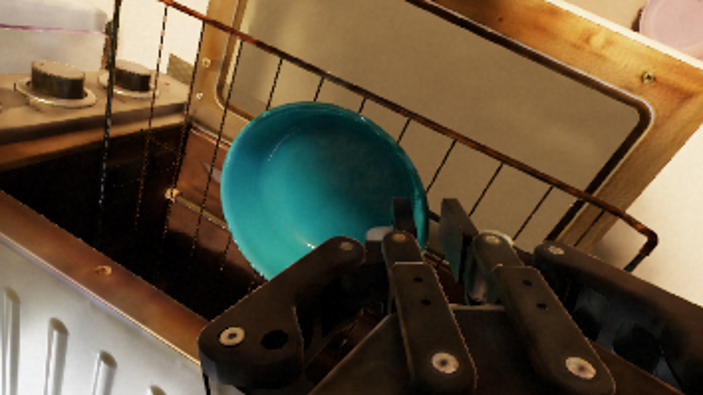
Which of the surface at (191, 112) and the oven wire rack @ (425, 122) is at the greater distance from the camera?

The surface at (191, 112)

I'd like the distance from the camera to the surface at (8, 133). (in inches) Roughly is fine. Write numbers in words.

Eight inches

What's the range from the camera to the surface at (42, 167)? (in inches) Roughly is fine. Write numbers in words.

Nine inches

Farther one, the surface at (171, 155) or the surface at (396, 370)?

The surface at (171, 155)

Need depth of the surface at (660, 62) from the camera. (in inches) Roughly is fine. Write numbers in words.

Nine inches

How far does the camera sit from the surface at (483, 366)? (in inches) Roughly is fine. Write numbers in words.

Three inches

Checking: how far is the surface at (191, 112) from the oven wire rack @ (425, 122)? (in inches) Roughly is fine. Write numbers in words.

Nine inches

